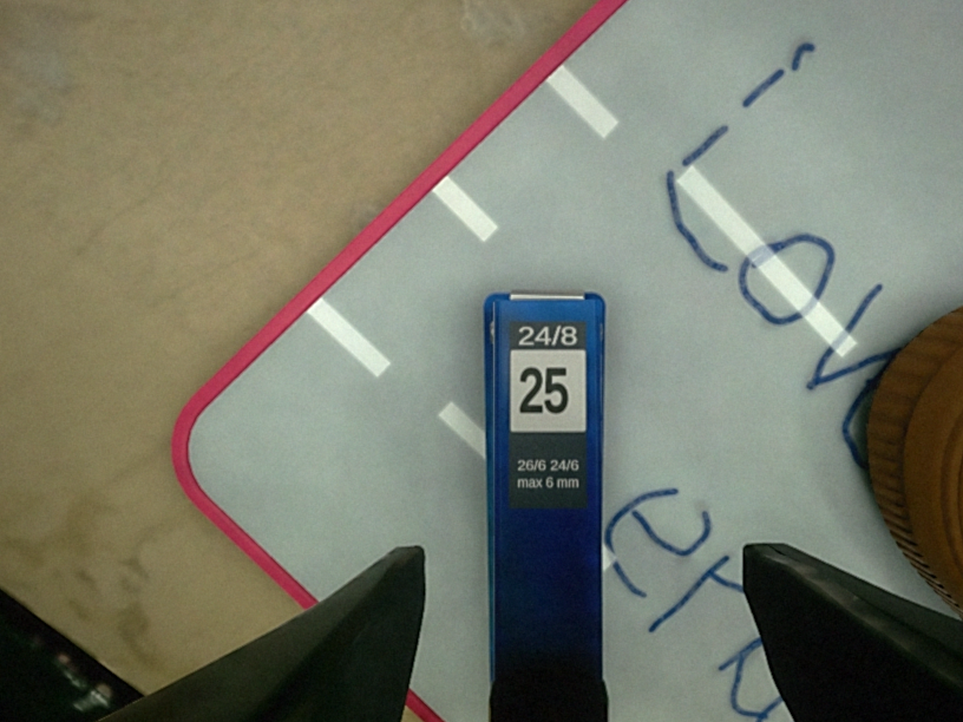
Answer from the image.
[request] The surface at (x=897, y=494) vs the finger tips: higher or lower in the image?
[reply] higher
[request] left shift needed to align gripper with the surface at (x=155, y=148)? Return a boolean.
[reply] true
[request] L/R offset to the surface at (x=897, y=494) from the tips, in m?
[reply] right by 0.09 metres
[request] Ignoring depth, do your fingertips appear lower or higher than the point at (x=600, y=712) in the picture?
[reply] higher
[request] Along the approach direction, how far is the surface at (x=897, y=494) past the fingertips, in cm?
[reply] 4 centimetres
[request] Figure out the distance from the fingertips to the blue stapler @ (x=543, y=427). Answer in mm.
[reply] 37 millimetres
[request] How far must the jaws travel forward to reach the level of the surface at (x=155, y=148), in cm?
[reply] 3 centimetres
